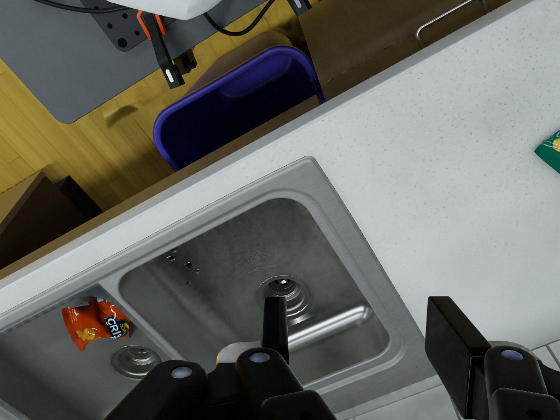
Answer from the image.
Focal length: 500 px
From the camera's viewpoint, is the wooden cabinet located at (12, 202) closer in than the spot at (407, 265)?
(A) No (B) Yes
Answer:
A
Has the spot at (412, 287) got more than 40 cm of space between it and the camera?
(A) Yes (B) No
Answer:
A
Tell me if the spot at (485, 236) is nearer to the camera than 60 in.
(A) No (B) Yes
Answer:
B
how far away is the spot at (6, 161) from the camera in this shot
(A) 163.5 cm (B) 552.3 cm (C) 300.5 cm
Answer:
A
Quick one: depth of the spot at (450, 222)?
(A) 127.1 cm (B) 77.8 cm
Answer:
B
